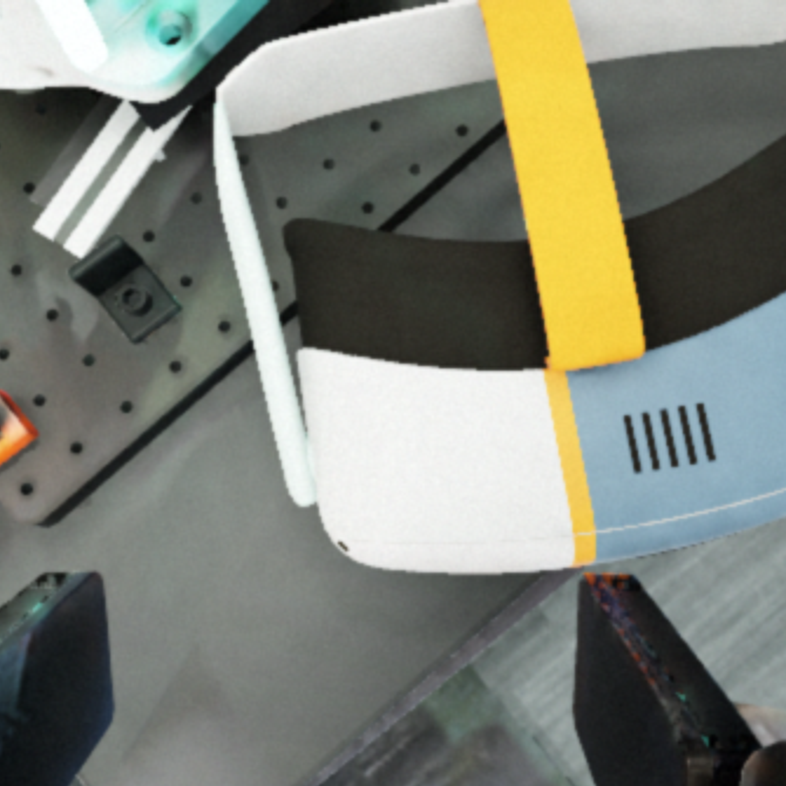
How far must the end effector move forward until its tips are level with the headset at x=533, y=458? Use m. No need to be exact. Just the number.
0.10
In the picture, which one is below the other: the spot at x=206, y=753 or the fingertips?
The spot at x=206, y=753
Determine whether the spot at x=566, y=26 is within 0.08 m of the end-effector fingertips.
No
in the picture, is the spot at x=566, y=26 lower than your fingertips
No
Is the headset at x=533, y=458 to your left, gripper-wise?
No
